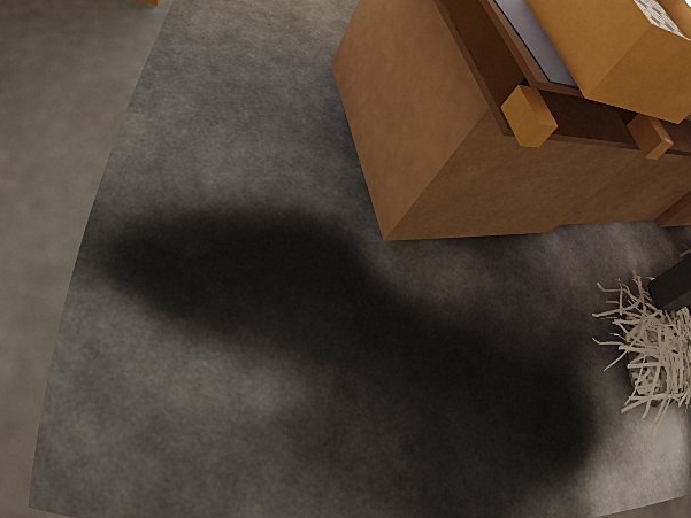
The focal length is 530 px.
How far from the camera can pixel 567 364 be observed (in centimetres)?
157.3

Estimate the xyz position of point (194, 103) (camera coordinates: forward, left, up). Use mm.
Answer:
(1558, 477, 477)

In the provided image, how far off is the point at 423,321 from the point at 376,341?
16.6cm

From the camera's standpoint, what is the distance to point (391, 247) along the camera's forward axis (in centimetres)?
155.9

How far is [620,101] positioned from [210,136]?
113.3 cm

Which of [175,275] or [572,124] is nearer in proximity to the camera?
[572,124]

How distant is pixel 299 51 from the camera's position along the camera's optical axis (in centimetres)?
184.3

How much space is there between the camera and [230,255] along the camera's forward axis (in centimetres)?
136.5

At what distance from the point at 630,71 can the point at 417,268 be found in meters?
0.872

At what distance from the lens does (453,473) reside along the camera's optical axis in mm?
1278

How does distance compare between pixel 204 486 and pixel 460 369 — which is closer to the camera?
pixel 204 486

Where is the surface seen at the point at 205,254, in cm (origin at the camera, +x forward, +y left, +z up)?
(134.0, 36.4, 0.8)

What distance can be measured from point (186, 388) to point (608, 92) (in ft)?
3.603

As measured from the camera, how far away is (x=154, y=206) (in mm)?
1350

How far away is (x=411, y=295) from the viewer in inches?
59.08

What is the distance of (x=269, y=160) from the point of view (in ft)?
5.105

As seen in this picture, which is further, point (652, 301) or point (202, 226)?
point (652, 301)
